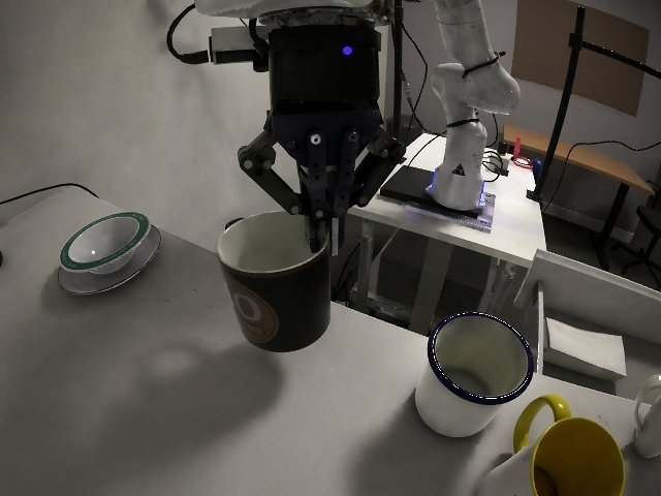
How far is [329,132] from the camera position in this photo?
0.663 ft

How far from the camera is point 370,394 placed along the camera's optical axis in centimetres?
28.0

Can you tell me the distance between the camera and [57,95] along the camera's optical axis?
59.6 cm

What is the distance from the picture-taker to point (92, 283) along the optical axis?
1.276ft

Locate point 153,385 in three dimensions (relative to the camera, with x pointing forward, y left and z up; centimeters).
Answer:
(27.3, 18.4, -14.3)

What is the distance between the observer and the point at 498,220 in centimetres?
85.0

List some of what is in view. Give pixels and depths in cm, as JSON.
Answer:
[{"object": "black patterned mug", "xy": [260, 261], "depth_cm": 29.9}, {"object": "white bowl", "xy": [112, 233], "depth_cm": 45.7}, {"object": "white mug", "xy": [490, 352], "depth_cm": 26.3}]

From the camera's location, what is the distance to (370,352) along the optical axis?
32.1 centimetres

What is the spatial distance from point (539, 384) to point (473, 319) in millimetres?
132

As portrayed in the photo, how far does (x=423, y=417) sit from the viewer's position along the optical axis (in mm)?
248

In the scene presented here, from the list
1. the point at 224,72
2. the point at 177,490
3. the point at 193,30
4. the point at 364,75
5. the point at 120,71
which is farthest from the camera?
the point at 224,72

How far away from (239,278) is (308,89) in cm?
13.2

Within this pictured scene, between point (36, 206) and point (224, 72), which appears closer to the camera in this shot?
point (36, 206)

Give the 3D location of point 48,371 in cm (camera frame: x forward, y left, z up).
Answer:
(25.9, 34.7, -15.1)

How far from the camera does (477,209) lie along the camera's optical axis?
0.834 metres

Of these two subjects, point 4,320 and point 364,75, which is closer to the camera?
point 364,75

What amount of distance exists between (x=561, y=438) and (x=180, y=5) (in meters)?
1.402

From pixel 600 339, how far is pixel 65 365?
917mm
